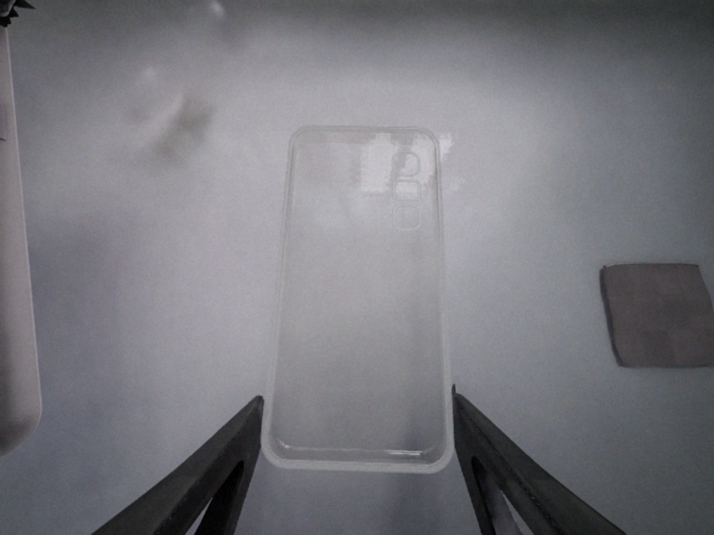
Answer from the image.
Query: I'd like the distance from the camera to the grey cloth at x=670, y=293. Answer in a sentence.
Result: The camera depth at the grey cloth at x=670, y=293 is 130 mm.
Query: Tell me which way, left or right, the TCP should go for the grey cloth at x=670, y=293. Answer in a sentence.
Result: Relative to the gripper, the grey cloth at x=670, y=293 is on the right.
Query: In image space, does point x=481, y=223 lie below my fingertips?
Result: No.
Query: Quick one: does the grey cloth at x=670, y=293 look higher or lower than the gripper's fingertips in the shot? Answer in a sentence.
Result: In the shot, the grey cloth at x=670, y=293 appears higher than the gripper's fingertips.
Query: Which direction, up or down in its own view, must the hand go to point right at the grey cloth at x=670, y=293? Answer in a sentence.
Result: In the camera picture, the jaws need to travel toward the grey cloth at x=670, y=293 by going up.
